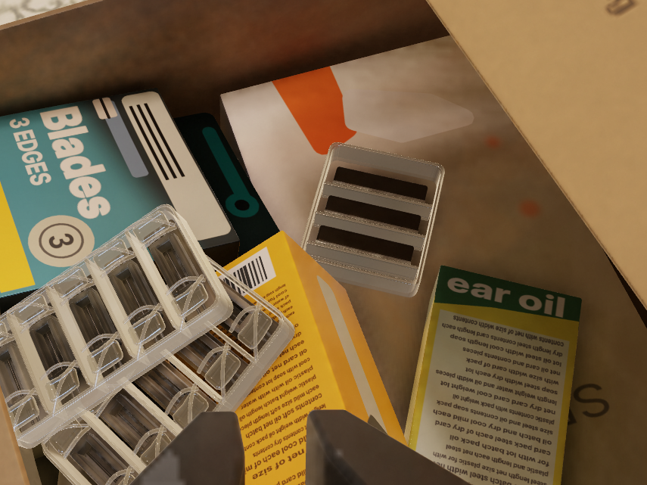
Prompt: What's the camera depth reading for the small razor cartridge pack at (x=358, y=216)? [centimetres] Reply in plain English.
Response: Its depth is about 35.7 centimetres.

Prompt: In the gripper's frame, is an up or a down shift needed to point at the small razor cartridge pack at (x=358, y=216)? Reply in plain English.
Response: Shift down.

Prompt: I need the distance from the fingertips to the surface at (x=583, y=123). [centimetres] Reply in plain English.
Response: That's about 9.7 centimetres.

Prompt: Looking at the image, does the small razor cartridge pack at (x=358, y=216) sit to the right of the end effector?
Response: yes

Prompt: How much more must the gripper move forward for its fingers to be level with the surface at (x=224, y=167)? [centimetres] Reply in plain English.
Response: Roughly 26.8 centimetres.

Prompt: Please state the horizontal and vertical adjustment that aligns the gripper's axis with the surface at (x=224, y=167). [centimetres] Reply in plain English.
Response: The gripper should go 0.7 centimetres right and 2.5 centimetres down.

